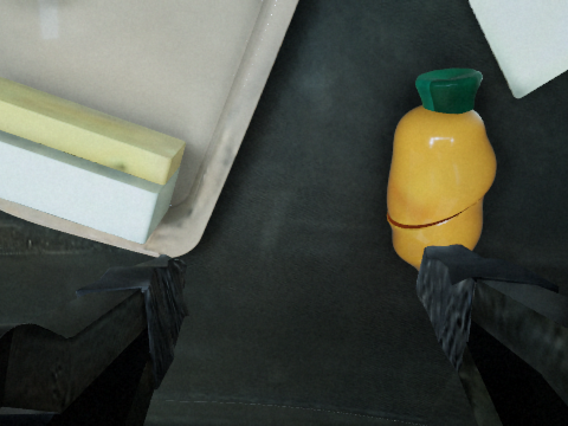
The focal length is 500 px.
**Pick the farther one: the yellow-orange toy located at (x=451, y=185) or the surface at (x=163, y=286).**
The more distant is the yellow-orange toy located at (x=451, y=185).

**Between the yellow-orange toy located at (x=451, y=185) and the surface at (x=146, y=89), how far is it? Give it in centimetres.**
11.9 cm

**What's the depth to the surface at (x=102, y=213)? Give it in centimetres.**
Approximately 18.0 cm.

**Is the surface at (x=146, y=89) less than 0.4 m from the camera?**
Yes.

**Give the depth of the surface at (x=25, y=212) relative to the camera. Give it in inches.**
Maybe 8.3 in.

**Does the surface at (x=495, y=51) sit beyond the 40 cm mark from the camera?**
No.

